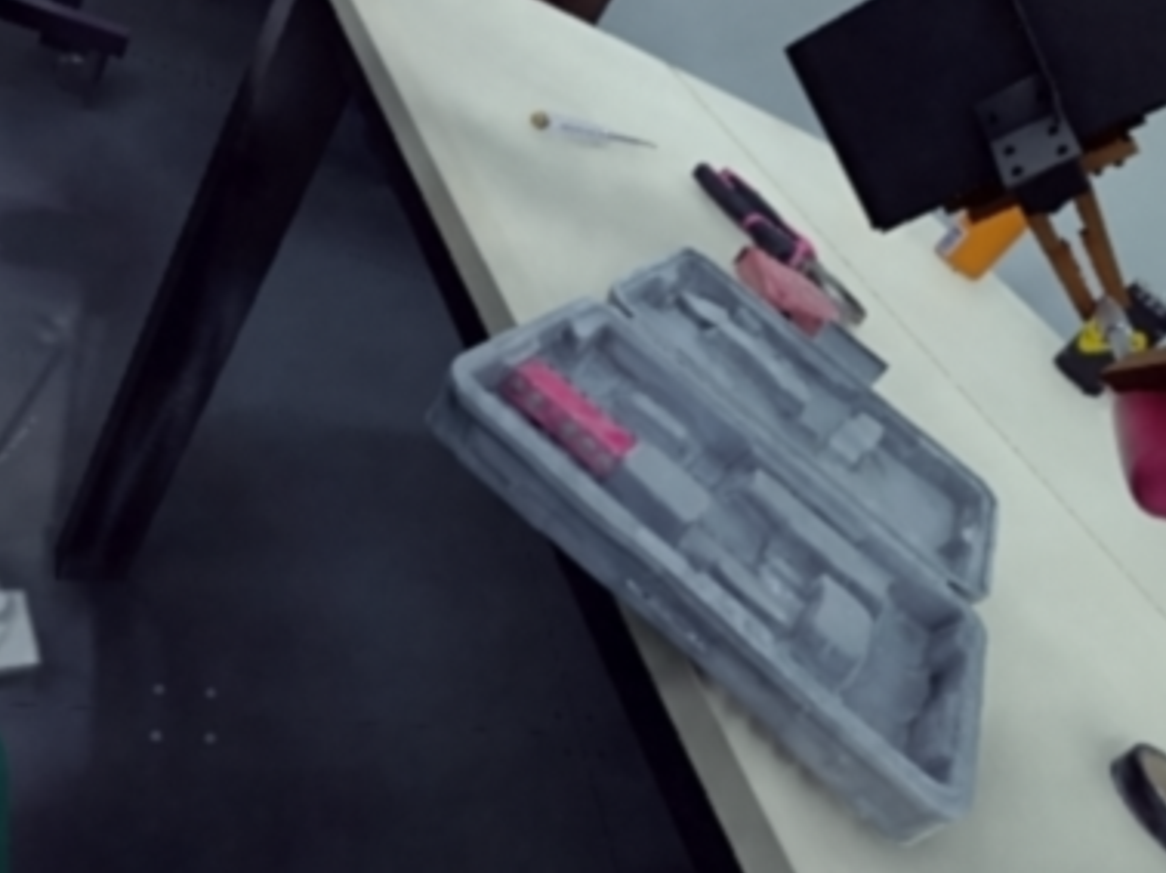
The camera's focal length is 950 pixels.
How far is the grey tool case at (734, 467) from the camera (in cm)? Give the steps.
Actual size ≈ 19.8 cm
Endpoints: (555, 308), (983, 688)
Apparent size = √((983 - 555)² + (688 - 308)²) = 572 px
Distance from the camera = focal length × actual size / apparent size = 950 × 19.8 / 572 = 32.9 cm
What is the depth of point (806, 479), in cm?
36.2
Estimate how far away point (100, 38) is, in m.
1.662
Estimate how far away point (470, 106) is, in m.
0.539
